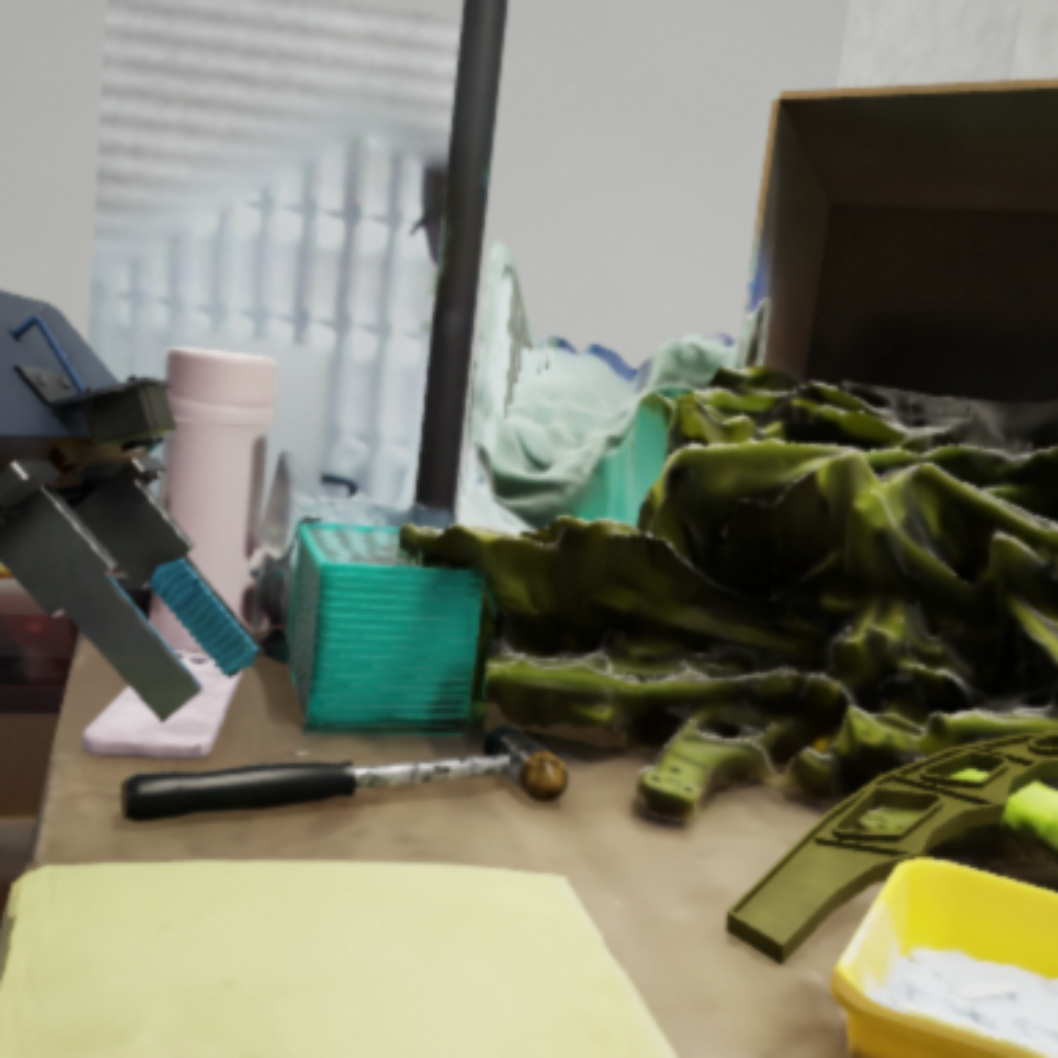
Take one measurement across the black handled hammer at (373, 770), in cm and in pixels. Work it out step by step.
Real size: about 20.0 cm
Endpoints: (121, 784), (561, 761)
Size in the image = sqrt((561 - 121)^2 + (784 - 761)^2) = 441 px
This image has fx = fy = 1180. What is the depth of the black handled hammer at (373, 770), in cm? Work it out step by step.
Depth = focal length * real size / size in the image = 1180 * 20.0 / 441 = 53.5 cm
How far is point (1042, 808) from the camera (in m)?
0.545
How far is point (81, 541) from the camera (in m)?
0.386
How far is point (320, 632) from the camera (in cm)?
63.3
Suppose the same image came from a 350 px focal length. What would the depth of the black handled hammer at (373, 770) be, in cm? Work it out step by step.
Depth = focal length * real size / size in the image = 350 * 20.0 / 441 = 15.9 cm
